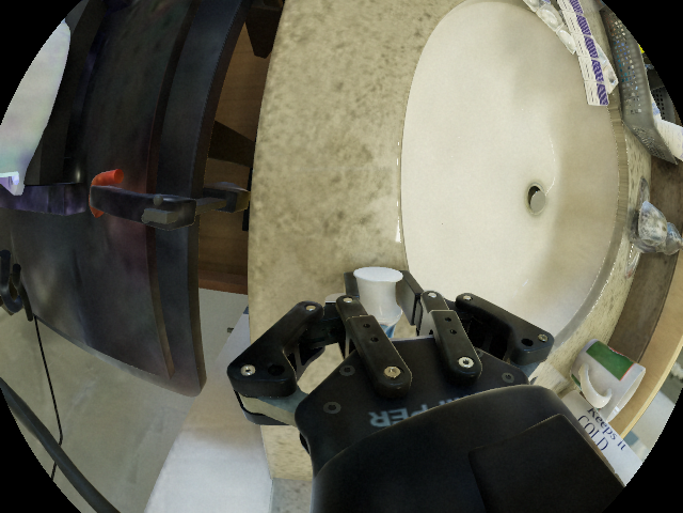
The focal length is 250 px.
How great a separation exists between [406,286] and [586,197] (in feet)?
1.237

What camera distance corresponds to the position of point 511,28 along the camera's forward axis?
0.163 m

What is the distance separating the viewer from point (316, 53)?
0.436ft

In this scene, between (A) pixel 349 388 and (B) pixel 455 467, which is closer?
(B) pixel 455 467

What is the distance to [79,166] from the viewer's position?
0.416 ft

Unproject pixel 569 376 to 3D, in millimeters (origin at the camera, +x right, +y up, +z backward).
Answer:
(358, -189, -247)

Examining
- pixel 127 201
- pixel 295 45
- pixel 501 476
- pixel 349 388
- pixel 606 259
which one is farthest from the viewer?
pixel 606 259

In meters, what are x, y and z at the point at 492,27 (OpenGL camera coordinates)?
(0.177, 0.269, -0.169)

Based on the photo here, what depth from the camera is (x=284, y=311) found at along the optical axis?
0.601ft

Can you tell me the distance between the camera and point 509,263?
338 millimetres

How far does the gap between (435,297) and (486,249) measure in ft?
0.861

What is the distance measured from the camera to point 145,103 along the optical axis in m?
0.123

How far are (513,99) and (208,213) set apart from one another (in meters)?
1.137

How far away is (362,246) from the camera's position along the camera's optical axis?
17.2cm

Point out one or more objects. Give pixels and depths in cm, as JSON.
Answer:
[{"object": "mug", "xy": [604, 366], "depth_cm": 17.9}]

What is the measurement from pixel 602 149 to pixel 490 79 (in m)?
0.201

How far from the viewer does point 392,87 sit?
0.467 feet
